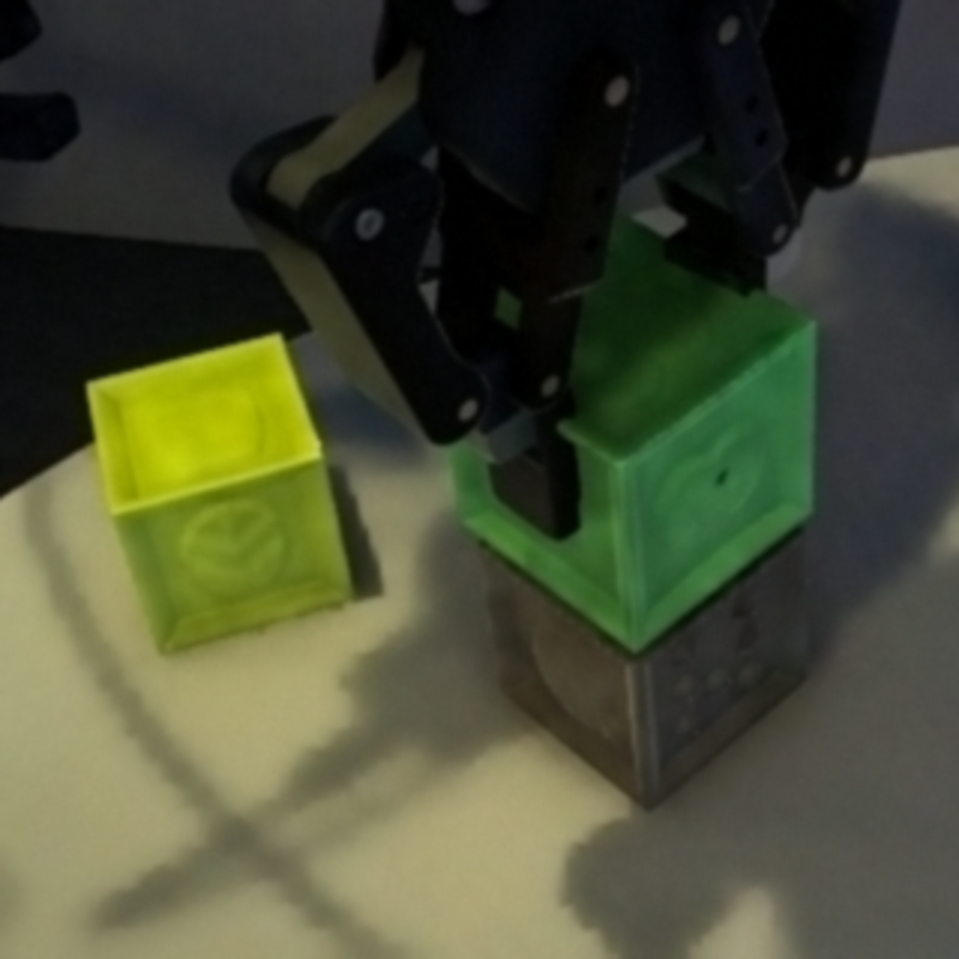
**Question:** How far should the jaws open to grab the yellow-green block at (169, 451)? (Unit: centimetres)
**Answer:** 5.3 cm

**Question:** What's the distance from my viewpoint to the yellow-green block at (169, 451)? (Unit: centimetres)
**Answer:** 46.2 cm

